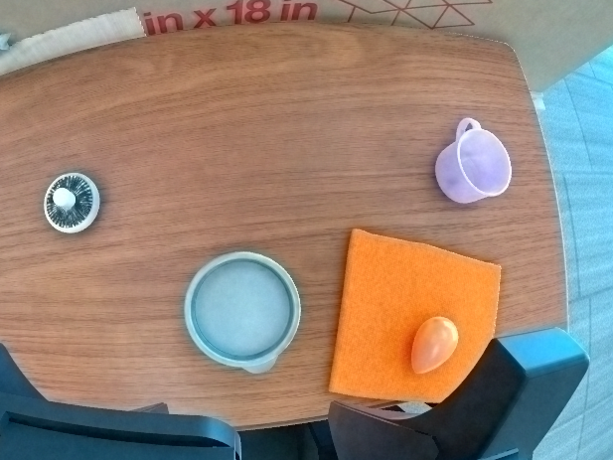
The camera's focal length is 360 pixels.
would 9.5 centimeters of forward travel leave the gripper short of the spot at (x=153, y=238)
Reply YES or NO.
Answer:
YES
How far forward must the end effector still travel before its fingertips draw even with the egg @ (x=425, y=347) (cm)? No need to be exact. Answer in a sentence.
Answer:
The forward offset of the egg @ (x=425, y=347) from the gripper's fingertips along the approach axis is 7 centimeters.
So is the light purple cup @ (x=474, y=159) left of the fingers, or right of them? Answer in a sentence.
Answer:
Compared with the jaws, the light purple cup @ (x=474, y=159) is off to the right.
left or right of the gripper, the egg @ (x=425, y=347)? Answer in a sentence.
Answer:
Relative to the gripper, the egg @ (x=425, y=347) is on the right.
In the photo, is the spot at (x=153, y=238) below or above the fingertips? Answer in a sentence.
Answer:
In the photo, the spot at (x=153, y=238) is above the fingertips.
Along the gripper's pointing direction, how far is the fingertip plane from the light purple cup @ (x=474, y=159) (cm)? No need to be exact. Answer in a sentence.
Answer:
The axial distance from the jaws to the light purple cup @ (x=474, y=159) is 16 centimeters.
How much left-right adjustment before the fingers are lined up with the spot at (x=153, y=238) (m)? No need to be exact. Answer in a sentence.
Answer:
To line the gripper up with the spot at (x=153, y=238), it needs to move 0.07 meters to the left.
